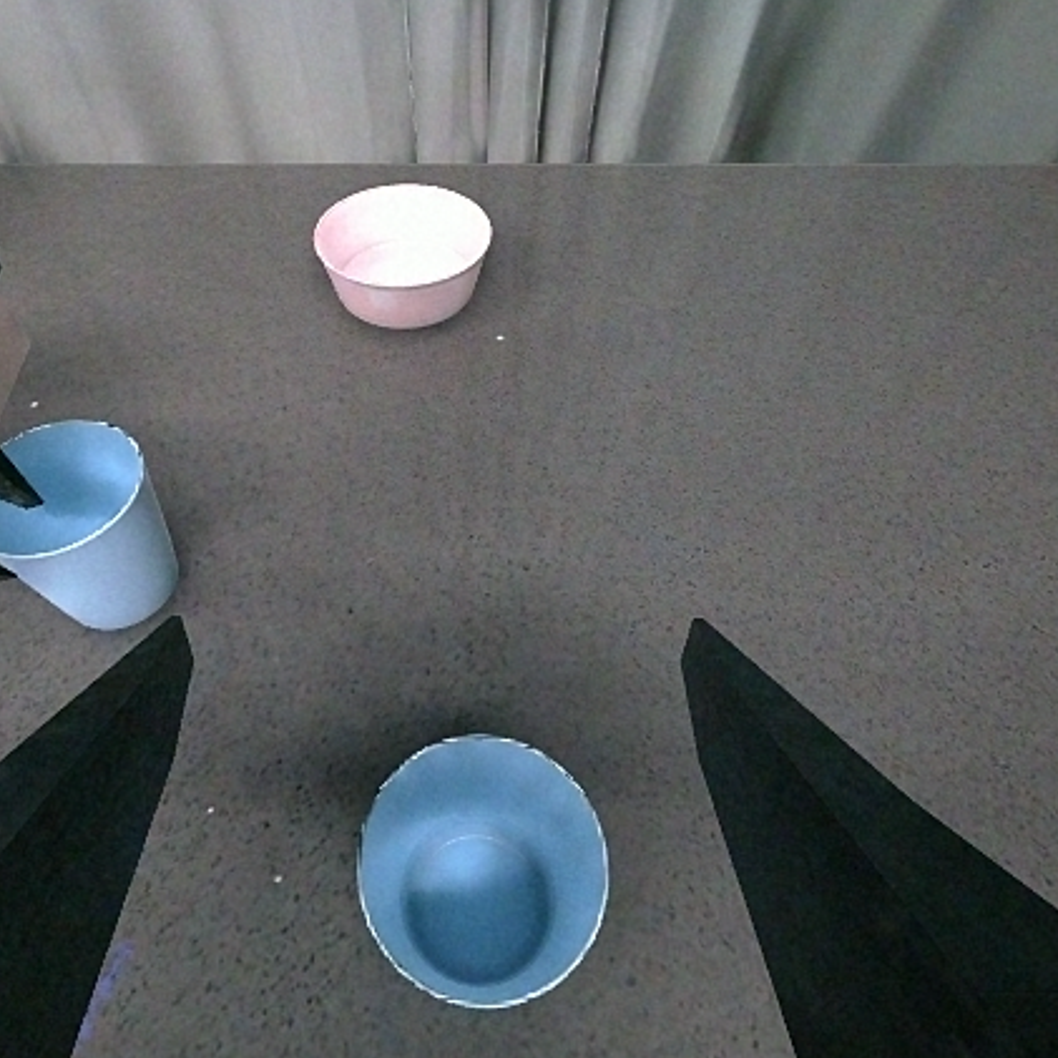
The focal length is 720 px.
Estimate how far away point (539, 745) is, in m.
0.33
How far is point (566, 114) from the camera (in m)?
0.63
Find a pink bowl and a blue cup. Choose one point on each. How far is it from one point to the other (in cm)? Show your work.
Pink bowl: pixel (418, 234), depth ≈ 55.4 cm
Blue cup: pixel (501, 835), depth ≈ 30.4 cm
Difference in the image plane ≈ 35.6 cm
Depth difference = 55.4 - 30.4 = 25.0 cm
Distance = √(difference in the image plane² + depth difference²) = √(35.6² + 25.0²) = 43.5 cm
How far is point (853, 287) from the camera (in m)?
0.53
